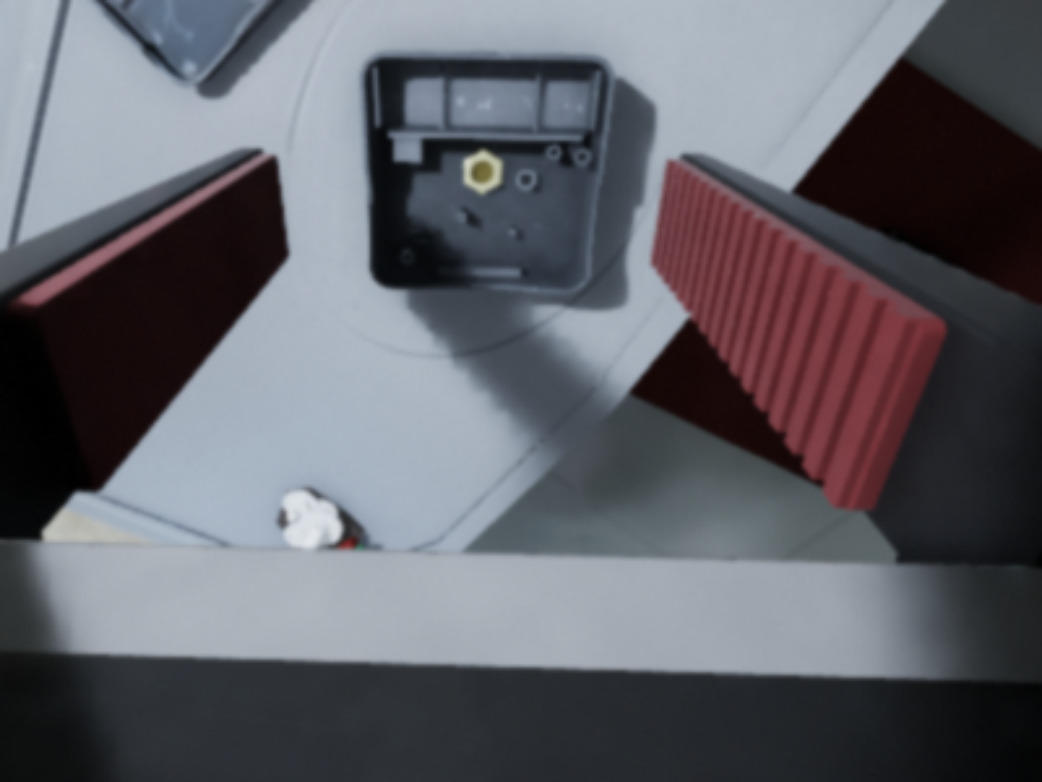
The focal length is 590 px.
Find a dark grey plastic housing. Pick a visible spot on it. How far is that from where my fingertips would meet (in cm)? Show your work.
Where the fingertips would meet: at (469, 197), depth ≈ 12.4 cm
Dark grey plastic housing: at (483, 186), depth ≈ 14.9 cm
Forward = object depth - fingertip depth = 14.9 - 12.4 = 2.5 cm
Right of the fingertips ≈ 0.4 cm
Down from the fingertips ≈ -0.8 cm
Straight-line distance = √(forward² + right² + down²) = √(2.5² + 0.4² + (-0.8)²) = 2.7 cm
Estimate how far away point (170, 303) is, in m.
0.073
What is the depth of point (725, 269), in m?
0.085
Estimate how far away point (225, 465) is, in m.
0.201
